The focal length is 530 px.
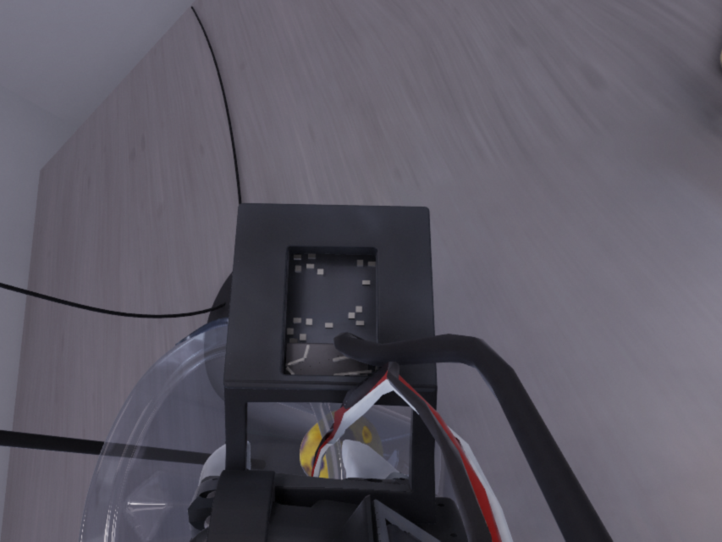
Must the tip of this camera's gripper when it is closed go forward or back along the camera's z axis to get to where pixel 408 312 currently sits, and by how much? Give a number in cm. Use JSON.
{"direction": "back", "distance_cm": 8.4}

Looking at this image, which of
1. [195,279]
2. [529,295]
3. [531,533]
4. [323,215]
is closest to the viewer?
[323,215]

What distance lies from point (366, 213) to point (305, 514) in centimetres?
7.0

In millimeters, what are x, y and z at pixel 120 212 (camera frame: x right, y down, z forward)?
(-393, -96, 843)

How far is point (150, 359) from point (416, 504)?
60.7 cm

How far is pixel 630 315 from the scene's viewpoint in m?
0.359

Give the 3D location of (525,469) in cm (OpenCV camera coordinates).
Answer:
(11.1, 13.4, 36.2)

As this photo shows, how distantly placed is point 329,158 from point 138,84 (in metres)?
0.597

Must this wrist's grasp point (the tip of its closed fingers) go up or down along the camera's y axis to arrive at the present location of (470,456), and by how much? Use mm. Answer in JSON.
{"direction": "up", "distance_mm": 52}

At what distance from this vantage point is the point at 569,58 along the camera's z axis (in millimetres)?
454

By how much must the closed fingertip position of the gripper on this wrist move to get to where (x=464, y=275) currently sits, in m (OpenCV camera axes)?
(0.103, -0.066, 0.233)

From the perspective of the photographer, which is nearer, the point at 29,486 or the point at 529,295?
the point at 529,295

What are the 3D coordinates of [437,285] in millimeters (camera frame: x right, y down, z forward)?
(64, 12, 452)

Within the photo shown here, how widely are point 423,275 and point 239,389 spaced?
0.164ft

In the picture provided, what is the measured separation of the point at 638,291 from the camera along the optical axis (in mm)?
361

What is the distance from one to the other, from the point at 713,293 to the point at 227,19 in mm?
800

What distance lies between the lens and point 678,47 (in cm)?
40.4

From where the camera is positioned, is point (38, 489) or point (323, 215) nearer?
point (323, 215)

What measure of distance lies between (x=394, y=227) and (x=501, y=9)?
0.474m

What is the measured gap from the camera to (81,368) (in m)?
0.745

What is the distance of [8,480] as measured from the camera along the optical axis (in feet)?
2.489

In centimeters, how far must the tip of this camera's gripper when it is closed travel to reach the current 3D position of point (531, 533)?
21.5

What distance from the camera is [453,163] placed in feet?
1.597

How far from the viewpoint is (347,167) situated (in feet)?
1.859

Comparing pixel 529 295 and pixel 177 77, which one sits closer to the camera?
pixel 529 295

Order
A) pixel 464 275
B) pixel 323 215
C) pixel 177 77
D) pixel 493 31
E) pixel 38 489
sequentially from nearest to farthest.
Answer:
1. pixel 323 215
2. pixel 464 275
3. pixel 493 31
4. pixel 38 489
5. pixel 177 77

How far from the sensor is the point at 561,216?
0.410m
